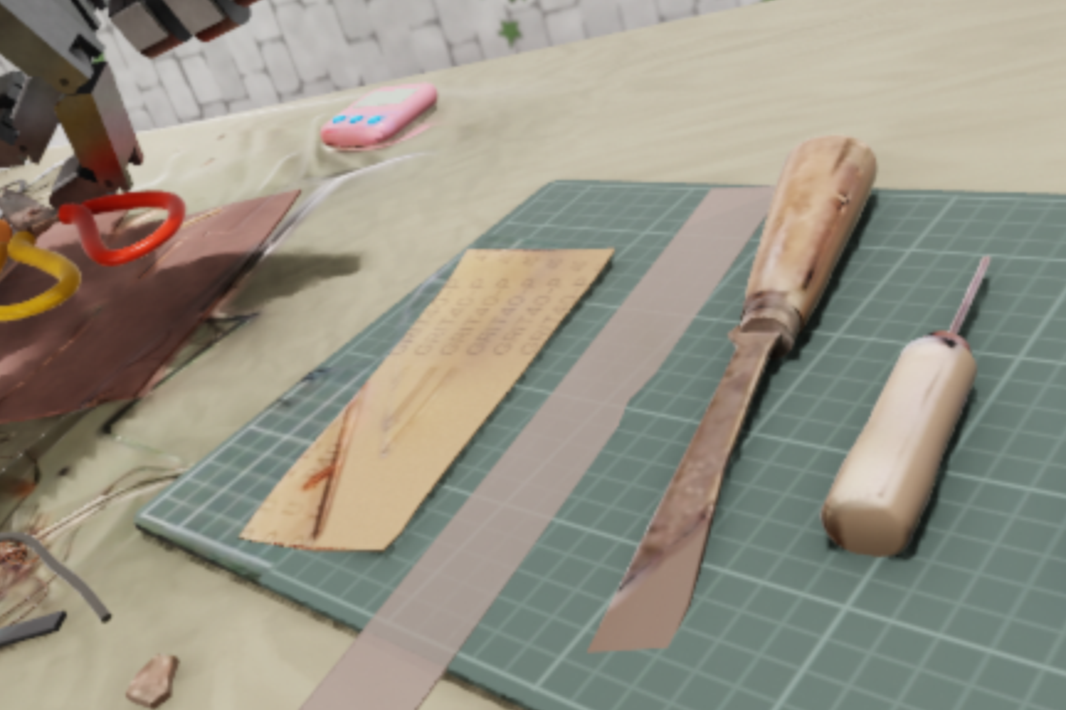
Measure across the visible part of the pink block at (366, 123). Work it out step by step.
Actual size: about 8.1 cm
Opposite edges: (331, 147), (427, 83)
Size in the image = sqrt((427 - 331)^2 + (147 - 83)^2) = 115 px
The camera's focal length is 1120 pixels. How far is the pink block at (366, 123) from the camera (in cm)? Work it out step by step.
Depth = focal length * actual size / size in the image = 1120 * 8.1 / 115 = 78.9 cm
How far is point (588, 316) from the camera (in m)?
0.47
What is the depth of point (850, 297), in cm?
42.0
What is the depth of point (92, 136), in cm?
59.4
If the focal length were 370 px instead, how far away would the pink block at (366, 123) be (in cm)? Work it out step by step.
Depth = focal length * actual size / size in the image = 370 * 8.1 / 115 = 26.1 cm
